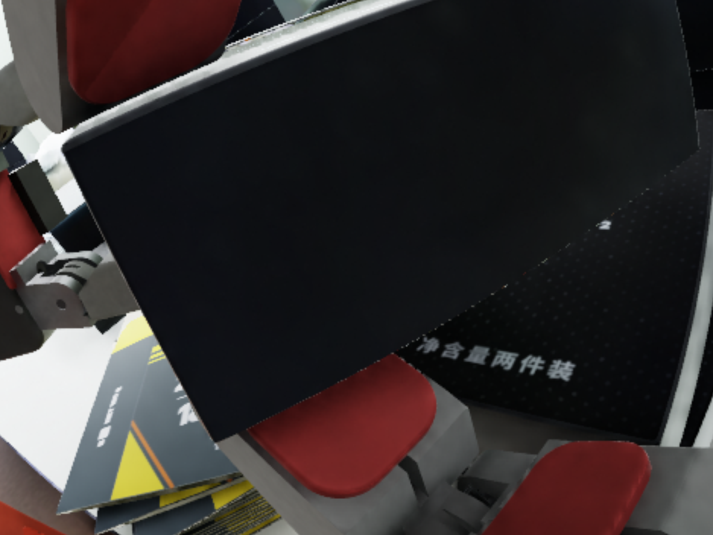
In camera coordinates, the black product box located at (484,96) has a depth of 3.5 in.
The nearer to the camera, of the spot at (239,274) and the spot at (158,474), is the spot at (239,274).
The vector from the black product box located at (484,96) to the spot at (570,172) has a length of 1.0 in.
